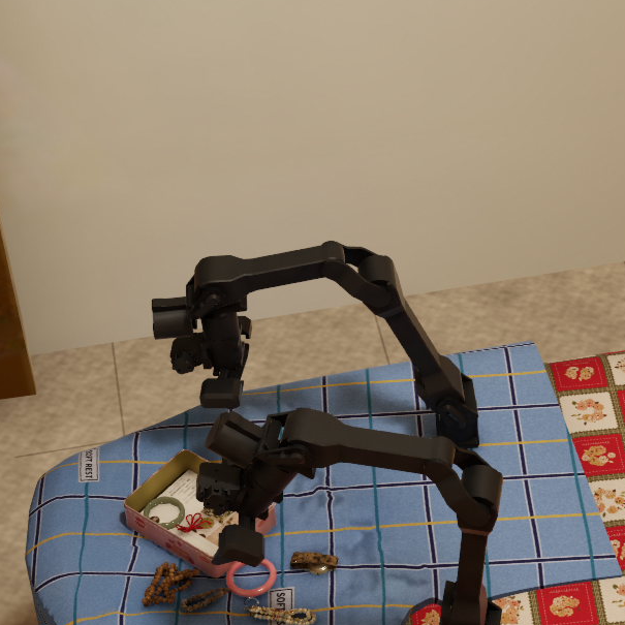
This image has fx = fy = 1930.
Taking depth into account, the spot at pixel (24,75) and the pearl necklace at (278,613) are 4.7 ft apart.
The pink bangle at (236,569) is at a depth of 10.0 ft.
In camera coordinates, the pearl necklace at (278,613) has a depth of 9.7 ft.
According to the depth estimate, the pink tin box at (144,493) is 10.3 ft from the camera.
